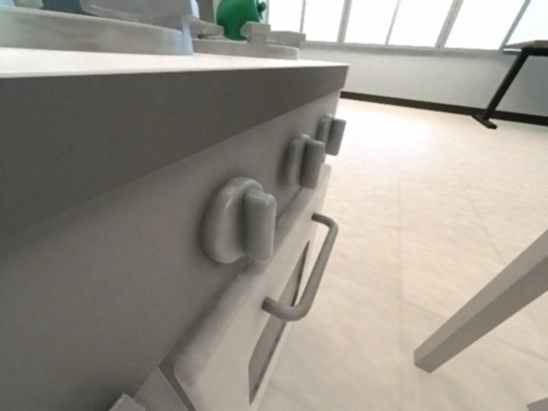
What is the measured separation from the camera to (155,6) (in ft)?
0.331

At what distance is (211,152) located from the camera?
2.73 inches

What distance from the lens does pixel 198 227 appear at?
2.96 inches

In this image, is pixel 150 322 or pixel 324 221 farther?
pixel 324 221

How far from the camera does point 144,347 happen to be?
0.069 m

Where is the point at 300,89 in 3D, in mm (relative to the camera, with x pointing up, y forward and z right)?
(61, 110, 14)

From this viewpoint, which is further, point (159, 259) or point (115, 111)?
point (159, 259)

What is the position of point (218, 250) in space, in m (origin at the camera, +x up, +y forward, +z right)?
(-0.016, 0.076, -0.020)

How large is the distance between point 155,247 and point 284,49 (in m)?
0.218

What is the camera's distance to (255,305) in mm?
129

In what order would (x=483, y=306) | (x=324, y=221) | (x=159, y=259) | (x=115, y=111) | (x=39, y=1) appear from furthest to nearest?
(x=483, y=306)
(x=324, y=221)
(x=39, y=1)
(x=159, y=259)
(x=115, y=111)

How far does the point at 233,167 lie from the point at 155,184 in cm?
3.5

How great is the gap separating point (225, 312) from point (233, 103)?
3.57 inches

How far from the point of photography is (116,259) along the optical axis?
0.166 ft

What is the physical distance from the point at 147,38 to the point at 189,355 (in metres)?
0.134

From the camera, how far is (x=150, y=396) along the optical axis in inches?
3.85

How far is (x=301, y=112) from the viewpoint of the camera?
137 mm

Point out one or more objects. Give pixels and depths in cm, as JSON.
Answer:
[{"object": "oven knob", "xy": [232, 225], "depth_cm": 7.8}, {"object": "oven door", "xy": [253, 327], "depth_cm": 14.0}]
